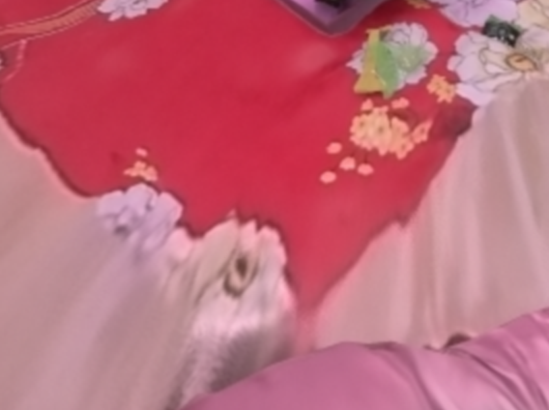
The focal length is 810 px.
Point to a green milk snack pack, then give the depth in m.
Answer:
(390, 67), 0.977 m

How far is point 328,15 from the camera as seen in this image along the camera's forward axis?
1.081 m

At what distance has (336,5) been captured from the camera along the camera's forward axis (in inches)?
42.39

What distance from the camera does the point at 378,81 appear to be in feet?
3.180

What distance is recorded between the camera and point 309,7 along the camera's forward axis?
110.3 cm

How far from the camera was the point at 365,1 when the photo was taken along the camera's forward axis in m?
1.055

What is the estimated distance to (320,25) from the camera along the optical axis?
1.061 meters
